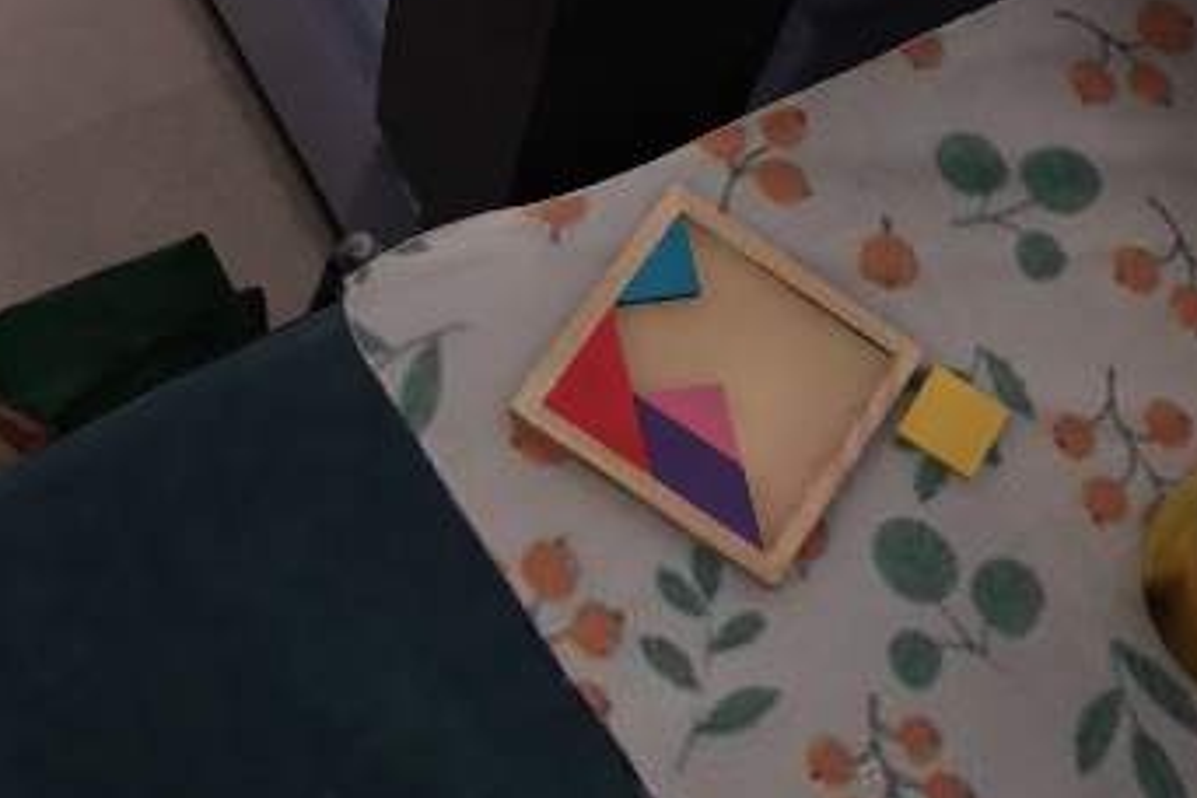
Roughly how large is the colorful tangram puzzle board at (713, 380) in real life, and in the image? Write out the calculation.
Physical span ≈ 11.9 cm
Edges: (590, 297), (848, 472)
Apparent span = sqrt((848 - 590)^2 + (472 - 297)^2) = 312 px
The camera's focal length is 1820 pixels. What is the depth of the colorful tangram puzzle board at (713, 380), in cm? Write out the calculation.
Distance from the camera = focal length * physical span / apparent span = 1820 * 11.9 / 312 = 69.4 cm
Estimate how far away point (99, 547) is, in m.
0.639
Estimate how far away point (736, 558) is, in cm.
67.7
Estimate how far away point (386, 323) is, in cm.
68.5
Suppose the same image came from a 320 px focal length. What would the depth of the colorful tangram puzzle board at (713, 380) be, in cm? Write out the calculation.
Distance from the camera = focal length * physical span / apparent span = 320 * 11.9 / 312 = 12.2 cm
